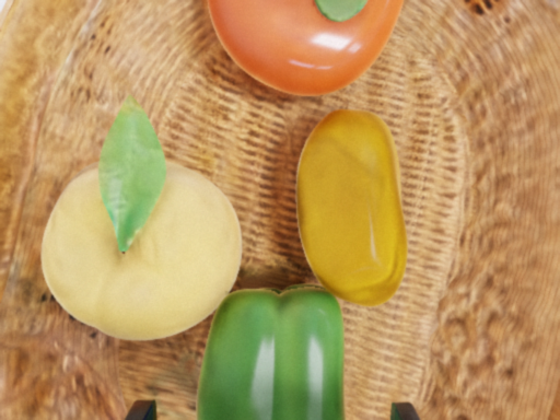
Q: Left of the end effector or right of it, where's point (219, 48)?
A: Left
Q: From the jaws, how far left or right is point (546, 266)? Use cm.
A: 12.6 centimetres to the right
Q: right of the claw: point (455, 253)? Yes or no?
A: Yes
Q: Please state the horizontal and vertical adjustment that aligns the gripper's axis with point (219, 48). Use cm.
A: 3.2 centimetres to the left / 15.3 centimetres up
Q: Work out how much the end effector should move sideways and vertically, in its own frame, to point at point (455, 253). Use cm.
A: 9.8 centimetres to the right / 4.2 centimetres up
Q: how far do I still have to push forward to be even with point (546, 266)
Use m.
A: About 0.031 metres
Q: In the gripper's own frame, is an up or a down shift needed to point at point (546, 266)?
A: Up
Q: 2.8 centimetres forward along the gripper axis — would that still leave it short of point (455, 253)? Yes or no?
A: Yes
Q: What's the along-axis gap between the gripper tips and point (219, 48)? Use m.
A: About 0.088 metres
